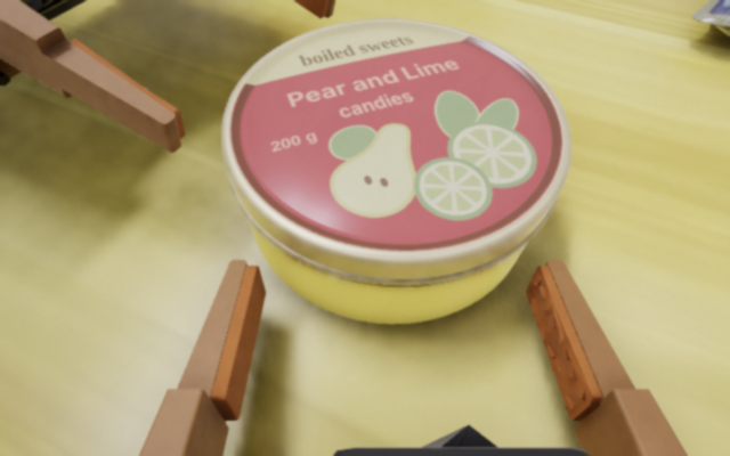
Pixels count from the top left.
Operator: Does the extended centerline of the gripper come within 0.03 meters of the spot at (172, 257)?
Robot: no
Operator: What about the spot at (67, 153), within 0.07 meters of the jaw tips?
Robot: no
Operator: Tell me the gap between the fingertips and the tin lid at pixel (368, 171). Answer in a sentence.
Robot: From the end effector fingertips to the tin lid at pixel (368, 171) it is 0.030 meters.
Operator: camera to the spot at (715, 189) distance pls
Answer in a sentence.
Robot: The spot at (715, 189) appears at a camera distance of 0.149 meters.
Operator: Looking at the image, how far left or right of the fingertips is the spot at (715, 189)? Answer in a sentence.
Robot: Seen from the wrist camera, the spot at (715, 189) is offset from the fingertips by 0.121 meters to the right.
